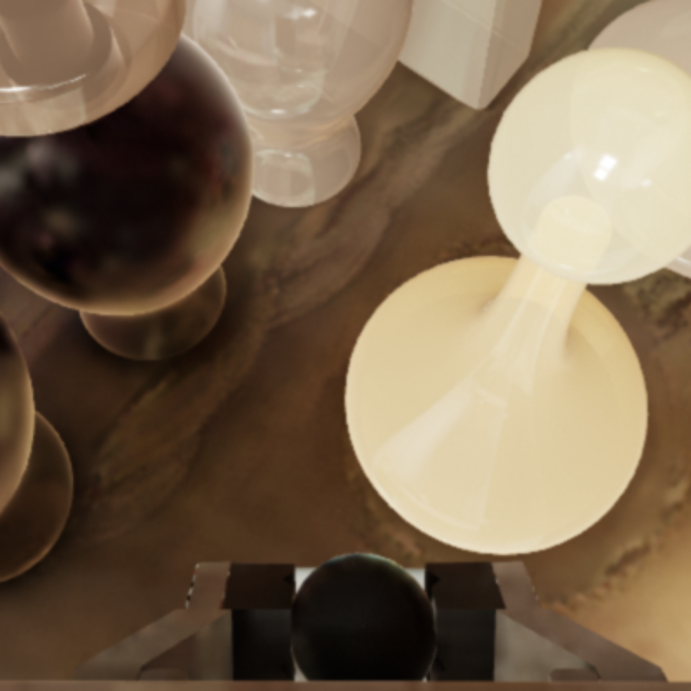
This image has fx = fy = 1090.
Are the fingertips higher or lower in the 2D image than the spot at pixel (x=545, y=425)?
In the 2D image, the fingertips appear lower than the spot at pixel (x=545, y=425).
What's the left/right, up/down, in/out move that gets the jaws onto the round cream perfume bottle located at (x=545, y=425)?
The move is 4.3 cm to the right, 0.3 cm up and 7.5 cm forward.
